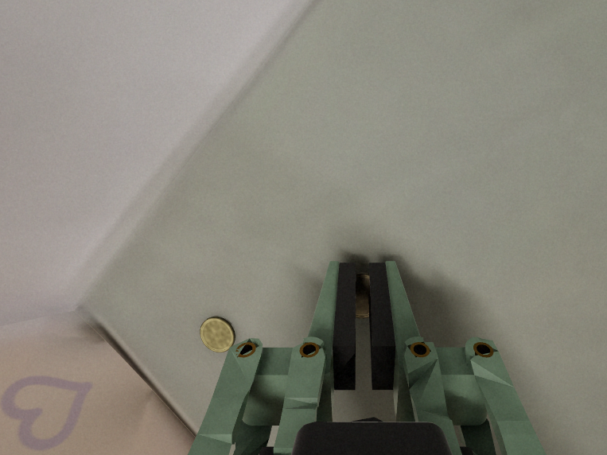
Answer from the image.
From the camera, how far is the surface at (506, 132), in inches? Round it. Around 6 inches.
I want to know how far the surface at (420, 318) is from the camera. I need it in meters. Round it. Around 0.18 meters.
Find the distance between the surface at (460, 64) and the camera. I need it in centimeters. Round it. Around 15 centimeters.
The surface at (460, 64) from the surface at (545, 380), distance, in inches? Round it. Around 6 inches.
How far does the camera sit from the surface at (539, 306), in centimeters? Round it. Around 16 centimeters.
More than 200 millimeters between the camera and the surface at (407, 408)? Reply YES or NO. NO.
